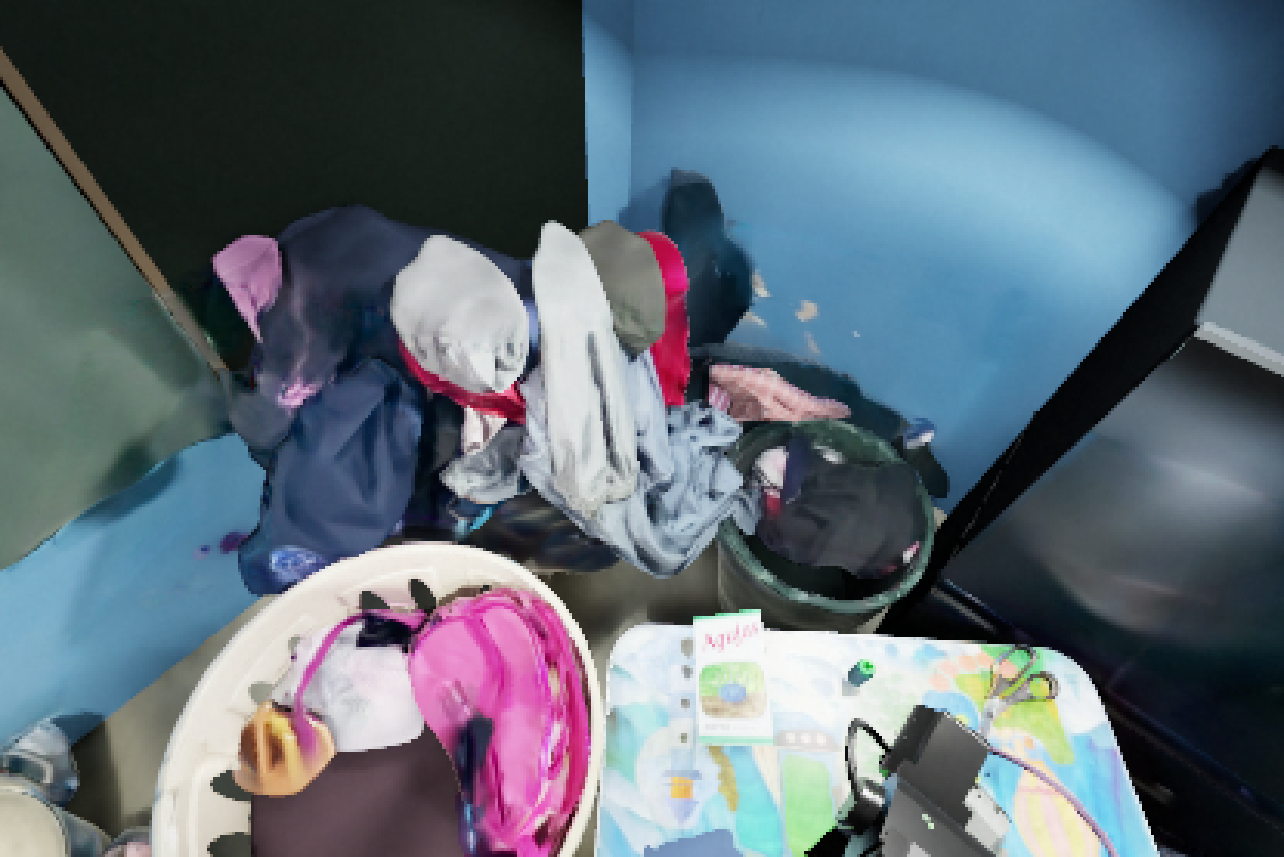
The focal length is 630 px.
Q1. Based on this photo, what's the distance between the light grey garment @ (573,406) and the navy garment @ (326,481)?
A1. Best guess: 31.6 cm.

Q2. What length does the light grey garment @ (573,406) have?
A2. Best guess, 40.4 cm.

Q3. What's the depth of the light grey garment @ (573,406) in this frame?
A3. The camera is 80.4 cm from the light grey garment @ (573,406).

